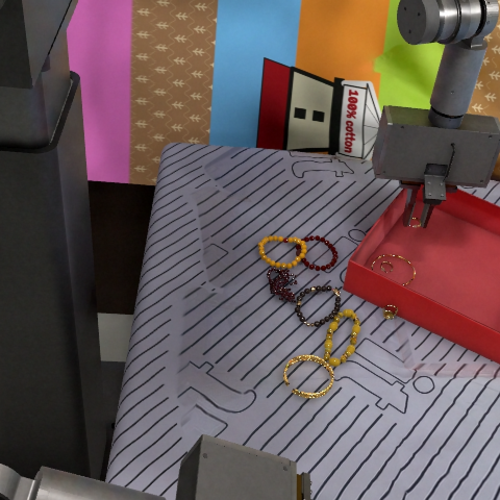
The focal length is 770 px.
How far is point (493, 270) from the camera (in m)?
1.09
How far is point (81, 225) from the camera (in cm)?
91.1
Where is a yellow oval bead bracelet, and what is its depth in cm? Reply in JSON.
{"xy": [334, 323], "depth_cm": 95.6}
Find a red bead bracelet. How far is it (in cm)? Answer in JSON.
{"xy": [332, 248], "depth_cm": 106.4}
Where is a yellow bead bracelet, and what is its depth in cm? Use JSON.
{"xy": [277, 266], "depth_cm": 102.3}
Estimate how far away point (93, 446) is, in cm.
113.7
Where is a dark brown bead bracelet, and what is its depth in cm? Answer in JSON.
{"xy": [299, 298], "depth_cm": 97.6}
